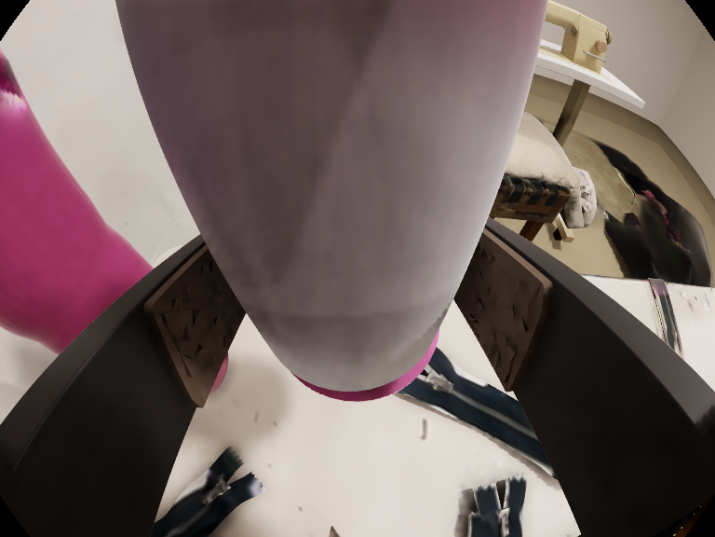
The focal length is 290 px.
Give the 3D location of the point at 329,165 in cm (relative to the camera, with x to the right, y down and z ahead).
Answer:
(-0.2, -0.7, 2.0)

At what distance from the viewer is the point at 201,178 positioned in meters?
0.023

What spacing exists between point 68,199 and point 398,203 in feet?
0.358

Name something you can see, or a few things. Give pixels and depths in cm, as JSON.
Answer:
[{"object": "zipper", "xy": [195, 502], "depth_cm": 12.7}]

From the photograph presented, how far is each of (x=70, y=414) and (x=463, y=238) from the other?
5.2 centimetres

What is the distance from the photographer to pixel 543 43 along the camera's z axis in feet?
2.752

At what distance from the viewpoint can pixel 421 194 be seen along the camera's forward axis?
0.024 metres

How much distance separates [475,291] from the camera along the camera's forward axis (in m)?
0.065

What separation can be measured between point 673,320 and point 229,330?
15.95 inches

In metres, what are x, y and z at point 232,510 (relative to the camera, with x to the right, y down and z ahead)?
(-0.081, 0.156, 0.130)

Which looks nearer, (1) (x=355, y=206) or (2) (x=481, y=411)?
(1) (x=355, y=206)

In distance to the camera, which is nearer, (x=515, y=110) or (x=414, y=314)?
(x=515, y=110)

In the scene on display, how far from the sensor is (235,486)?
14.2 centimetres

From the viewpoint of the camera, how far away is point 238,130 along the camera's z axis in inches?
0.71

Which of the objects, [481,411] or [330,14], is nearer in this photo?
[330,14]

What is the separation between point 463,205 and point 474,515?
19.6 cm

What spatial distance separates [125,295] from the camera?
38 mm

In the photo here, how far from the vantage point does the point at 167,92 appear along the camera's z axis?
1.6 cm
